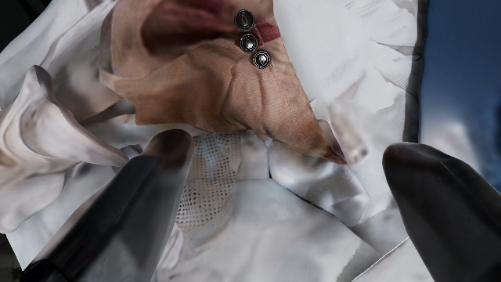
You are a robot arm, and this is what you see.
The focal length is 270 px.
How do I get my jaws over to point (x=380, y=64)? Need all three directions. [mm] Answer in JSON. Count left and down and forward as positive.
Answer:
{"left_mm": -81, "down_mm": -5, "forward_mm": 111}
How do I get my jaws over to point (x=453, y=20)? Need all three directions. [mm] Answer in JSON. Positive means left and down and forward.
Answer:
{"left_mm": -136, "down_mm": -33, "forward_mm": 129}
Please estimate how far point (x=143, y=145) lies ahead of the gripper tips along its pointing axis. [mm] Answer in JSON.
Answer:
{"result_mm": 86}
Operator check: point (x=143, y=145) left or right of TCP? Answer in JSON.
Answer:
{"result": "left"}
